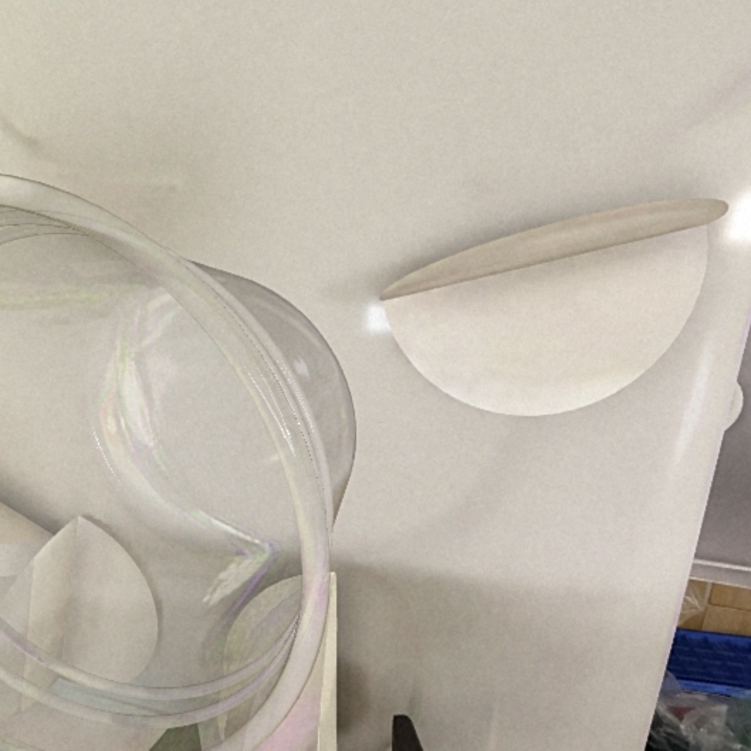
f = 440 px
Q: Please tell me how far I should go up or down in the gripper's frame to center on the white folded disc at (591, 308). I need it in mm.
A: 84 up
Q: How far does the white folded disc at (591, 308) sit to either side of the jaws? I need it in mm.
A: 51 right
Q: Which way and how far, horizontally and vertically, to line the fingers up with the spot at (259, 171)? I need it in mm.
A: 6 left; 107 up
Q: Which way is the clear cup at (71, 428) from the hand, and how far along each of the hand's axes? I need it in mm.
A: 50 left; 56 up; 25 forward
